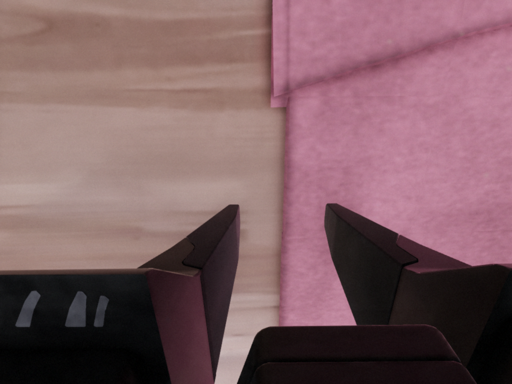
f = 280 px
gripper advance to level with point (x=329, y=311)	0.032 m
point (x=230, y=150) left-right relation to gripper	Left
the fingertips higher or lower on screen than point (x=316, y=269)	Higher
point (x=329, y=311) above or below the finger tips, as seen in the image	Below
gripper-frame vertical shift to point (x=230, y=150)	Up 0.018 m
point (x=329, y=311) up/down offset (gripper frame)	Down 0.088 m
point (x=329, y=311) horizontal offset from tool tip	Right 0.037 m
